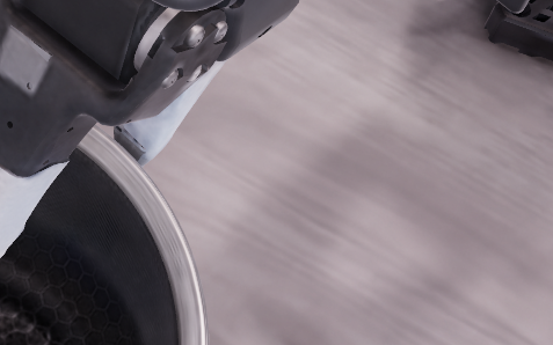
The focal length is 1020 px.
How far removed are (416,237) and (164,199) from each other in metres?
0.133

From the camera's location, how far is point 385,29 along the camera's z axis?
1.368ft

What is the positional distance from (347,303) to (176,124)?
0.113m

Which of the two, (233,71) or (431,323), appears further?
(233,71)

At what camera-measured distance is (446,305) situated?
35.6cm

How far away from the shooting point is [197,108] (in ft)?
1.248

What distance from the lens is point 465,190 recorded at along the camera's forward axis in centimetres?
38.3

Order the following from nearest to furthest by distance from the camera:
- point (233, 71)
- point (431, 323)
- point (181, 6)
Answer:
1. point (181, 6)
2. point (431, 323)
3. point (233, 71)

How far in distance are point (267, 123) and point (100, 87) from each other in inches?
7.34

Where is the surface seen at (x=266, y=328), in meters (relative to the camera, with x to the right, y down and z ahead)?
(-0.004, 0.051, 0.340)

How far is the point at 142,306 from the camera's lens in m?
0.293

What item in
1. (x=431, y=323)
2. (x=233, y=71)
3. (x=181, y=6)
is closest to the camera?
(x=181, y=6)

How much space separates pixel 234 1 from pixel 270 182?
0.181 meters

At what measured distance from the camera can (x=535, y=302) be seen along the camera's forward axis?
0.363 metres

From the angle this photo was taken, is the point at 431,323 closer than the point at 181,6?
No

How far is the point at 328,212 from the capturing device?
36.7 cm

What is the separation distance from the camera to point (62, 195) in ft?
0.972

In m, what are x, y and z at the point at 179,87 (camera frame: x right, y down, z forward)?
(-0.020, -0.017, 0.203)

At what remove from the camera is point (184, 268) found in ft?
0.834

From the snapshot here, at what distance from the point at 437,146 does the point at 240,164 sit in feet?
0.253

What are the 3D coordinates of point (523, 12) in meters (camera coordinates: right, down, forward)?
(0.100, -0.065, 0.417)

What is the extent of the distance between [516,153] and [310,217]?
3.49 inches
